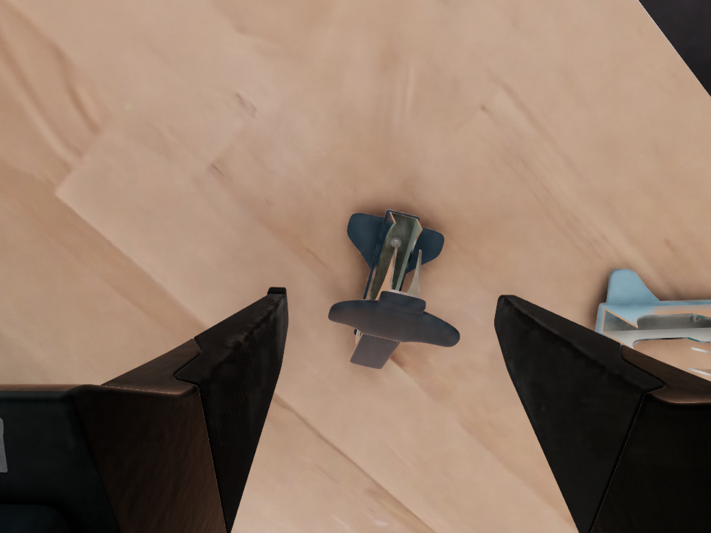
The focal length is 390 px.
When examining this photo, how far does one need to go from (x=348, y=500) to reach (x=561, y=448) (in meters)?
0.128

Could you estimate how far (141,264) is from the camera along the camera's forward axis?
0.150m

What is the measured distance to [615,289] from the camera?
0.478 feet

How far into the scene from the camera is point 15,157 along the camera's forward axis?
5.52 inches

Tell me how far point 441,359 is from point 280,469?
8.8 centimetres

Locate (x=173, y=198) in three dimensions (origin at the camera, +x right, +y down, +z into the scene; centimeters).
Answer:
(-6.8, -2.5, 14.3)

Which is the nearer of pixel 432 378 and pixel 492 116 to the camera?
pixel 492 116

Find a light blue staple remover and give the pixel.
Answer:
(654,317)

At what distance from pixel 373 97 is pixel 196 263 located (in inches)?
3.55

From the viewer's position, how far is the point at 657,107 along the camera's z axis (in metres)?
0.134

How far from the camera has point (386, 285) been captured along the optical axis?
10.7 centimetres

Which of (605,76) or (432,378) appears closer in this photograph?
(605,76)

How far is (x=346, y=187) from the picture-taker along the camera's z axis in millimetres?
142

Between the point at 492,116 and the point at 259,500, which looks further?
the point at 259,500

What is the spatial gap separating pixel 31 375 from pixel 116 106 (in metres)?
0.118

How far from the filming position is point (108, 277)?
0.151 metres

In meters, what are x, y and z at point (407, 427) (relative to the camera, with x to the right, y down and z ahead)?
(0.023, 0.069, 0.167)

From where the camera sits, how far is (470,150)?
5.44 inches
